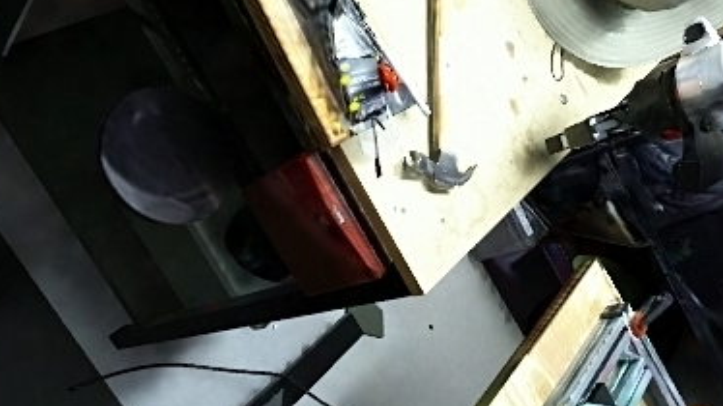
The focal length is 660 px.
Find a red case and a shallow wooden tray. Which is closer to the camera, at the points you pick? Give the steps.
Red case: at (321, 250), depth ≈ 71.7 cm
Shallow wooden tray: at (337, 130), depth ≈ 62.9 cm
Depths: 62.9 < 71.7
Closer to the camera: shallow wooden tray
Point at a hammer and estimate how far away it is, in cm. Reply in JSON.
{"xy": [443, 124], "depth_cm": 72.7}
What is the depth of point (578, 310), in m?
1.040
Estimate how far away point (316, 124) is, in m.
0.622
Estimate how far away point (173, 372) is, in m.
1.455
